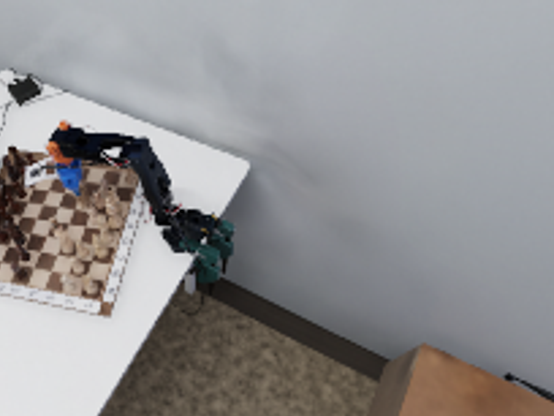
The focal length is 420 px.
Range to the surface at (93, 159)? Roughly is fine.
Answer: The depth is 68 cm.
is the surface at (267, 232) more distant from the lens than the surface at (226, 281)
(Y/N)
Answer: N.
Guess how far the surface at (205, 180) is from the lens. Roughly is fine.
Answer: It's roughly 97 cm from the lens.
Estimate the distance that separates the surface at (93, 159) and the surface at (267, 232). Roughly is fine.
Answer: I get 65 cm.
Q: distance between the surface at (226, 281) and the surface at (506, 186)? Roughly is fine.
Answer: About 100 cm apart.
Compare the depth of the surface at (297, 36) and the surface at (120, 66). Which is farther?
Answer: It would be the surface at (120, 66).
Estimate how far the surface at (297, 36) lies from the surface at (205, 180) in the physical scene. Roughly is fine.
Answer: Around 36 cm, point to point.
